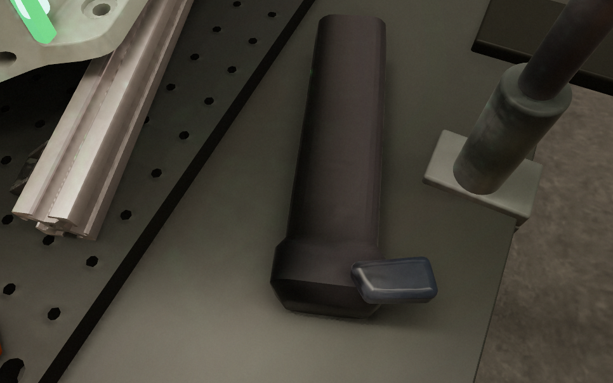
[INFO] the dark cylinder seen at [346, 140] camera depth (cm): 18.9
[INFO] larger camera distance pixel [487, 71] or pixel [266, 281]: pixel [487, 71]
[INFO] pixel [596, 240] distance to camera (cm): 97.5
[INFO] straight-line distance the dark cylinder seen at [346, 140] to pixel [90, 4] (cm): 14.1
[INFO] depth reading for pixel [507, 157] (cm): 17.2
